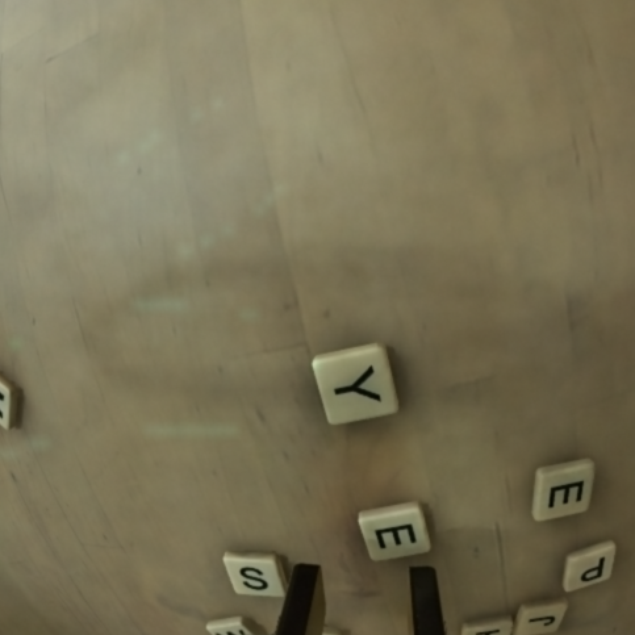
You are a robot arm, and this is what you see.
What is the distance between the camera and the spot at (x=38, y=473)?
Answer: The spot at (x=38, y=473) sits about 0.141 m away.
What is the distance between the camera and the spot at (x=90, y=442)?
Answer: The spot at (x=90, y=442) sits about 0.132 m away.
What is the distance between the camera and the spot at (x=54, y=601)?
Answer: The spot at (x=54, y=601) sits about 0.163 m away.
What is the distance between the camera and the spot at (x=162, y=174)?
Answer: The spot at (x=162, y=174) sits about 0.109 m away.
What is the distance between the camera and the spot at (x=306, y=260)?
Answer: The spot at (x=306, y=260) sits about 0.109 m away.
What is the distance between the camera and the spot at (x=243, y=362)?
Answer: The spot at (x=243, y=362) sits about 0.117 m away.
